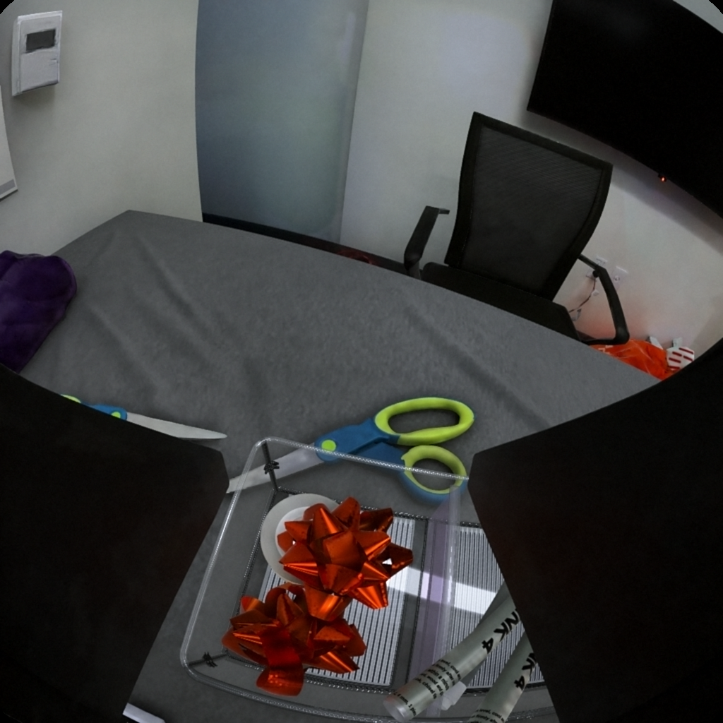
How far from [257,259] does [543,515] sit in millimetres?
415

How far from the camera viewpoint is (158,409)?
0.761 feet

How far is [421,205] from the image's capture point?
1.472 m

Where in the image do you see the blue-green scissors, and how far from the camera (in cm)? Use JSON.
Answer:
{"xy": [349, 439], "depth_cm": 23.2}

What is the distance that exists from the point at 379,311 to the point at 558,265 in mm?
840

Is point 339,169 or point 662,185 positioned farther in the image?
point 339,169

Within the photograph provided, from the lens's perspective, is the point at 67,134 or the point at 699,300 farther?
the point at 699,300

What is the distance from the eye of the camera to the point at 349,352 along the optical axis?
30.9 centimetres

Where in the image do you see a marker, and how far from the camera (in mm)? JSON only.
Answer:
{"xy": [430, 684], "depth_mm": 91}

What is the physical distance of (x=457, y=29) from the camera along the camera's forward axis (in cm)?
87.4

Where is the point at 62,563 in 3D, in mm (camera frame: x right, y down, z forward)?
(-39, 26, 27)

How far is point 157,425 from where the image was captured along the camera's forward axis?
0.219 metres

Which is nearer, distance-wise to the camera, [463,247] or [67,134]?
[67,134]

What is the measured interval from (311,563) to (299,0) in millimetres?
1916

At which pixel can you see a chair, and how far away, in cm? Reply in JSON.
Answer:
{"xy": [522, 215], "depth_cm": 87.6}

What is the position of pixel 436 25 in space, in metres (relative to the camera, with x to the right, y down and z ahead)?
(0.300, -1.341, 0.888)

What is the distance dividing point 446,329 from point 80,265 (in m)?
0.496

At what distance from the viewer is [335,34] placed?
1.029m

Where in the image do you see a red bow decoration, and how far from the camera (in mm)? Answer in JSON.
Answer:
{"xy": [295, 648], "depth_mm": 120}

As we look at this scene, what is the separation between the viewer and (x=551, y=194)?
0.813m

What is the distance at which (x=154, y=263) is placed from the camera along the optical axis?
374mm
